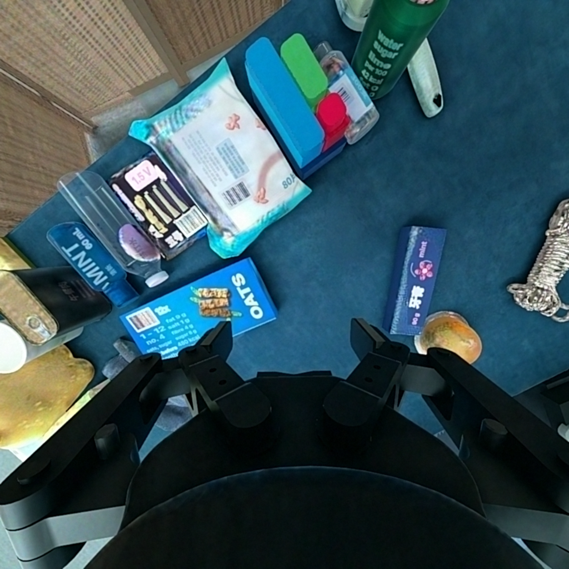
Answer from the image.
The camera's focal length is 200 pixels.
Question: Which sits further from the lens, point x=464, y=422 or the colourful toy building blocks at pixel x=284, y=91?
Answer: The colourful toy building blocks at pixel x=284, y=91

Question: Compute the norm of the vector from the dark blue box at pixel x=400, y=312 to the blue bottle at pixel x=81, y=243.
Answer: 47.0 cm

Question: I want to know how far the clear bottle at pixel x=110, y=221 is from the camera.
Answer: 26.5 cm

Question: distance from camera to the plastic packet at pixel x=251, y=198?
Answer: 24.8 cm

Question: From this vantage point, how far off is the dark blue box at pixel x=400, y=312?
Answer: 30.5 cm

